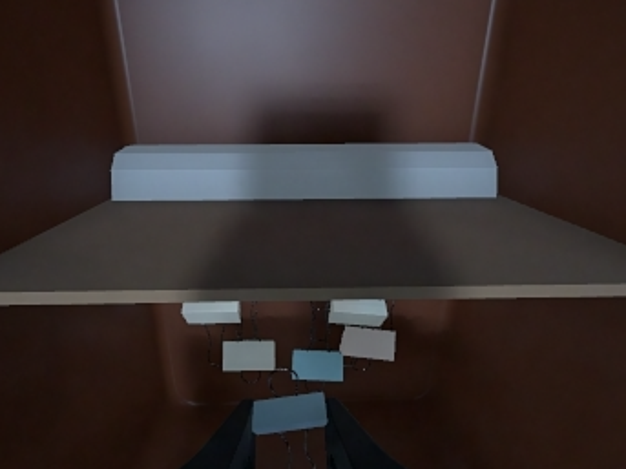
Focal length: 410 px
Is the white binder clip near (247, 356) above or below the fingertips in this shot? Above
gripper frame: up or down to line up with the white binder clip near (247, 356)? Down
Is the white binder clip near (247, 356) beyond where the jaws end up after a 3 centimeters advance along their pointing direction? Yep
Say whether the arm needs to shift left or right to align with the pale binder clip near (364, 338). Right
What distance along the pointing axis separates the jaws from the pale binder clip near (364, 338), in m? About 0.046 meters
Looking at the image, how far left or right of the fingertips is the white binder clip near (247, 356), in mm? 16 millimeters to the left
